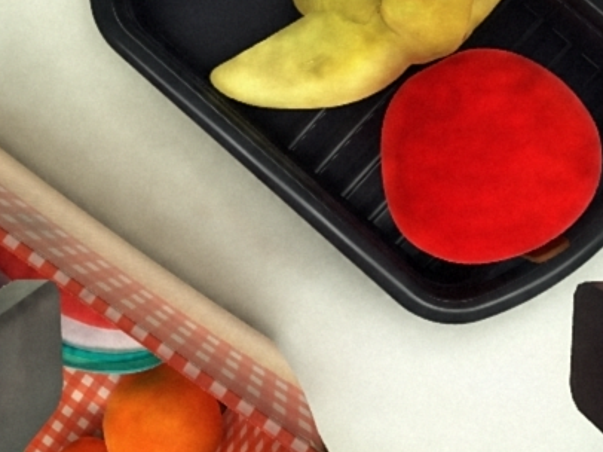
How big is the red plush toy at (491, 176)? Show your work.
True size ≈ 7.5 cm
Edge pixels: (491, 49), (491, 261)
Size in pixels = 261 - 49 = 212 px
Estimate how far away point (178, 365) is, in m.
0.177
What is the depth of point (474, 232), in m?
0.182
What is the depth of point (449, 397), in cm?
26.9
